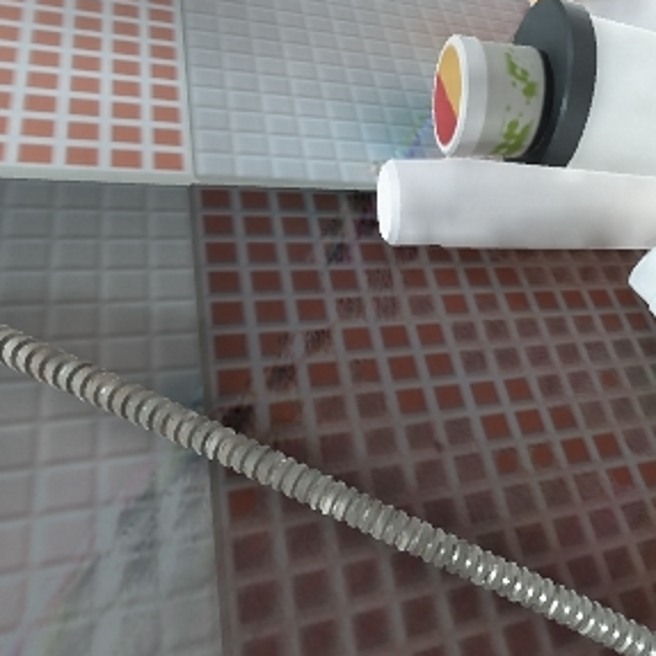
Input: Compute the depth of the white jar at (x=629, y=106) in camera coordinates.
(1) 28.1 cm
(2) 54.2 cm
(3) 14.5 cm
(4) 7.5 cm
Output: (1) 28.1 cm
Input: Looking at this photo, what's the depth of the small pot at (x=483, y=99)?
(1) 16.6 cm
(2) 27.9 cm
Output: (2) 27.9 cm
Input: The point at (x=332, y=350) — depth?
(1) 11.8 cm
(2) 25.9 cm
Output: (2) 25.9 cm
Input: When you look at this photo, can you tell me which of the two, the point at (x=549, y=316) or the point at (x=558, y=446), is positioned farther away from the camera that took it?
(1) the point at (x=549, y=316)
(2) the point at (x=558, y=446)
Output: (1) the point at (x=549, y=316)
